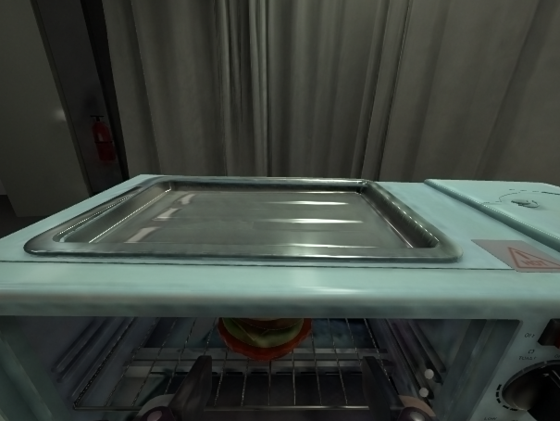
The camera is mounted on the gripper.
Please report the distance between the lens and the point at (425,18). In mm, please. 1017 mm.
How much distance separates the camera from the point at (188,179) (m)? 0.245 m or so.
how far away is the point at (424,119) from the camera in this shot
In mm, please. The depth is 1083 mm.
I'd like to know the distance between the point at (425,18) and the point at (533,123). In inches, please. About 27.2 in, straight-line.
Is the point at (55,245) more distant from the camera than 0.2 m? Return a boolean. false
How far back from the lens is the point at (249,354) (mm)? 174 mm or so.
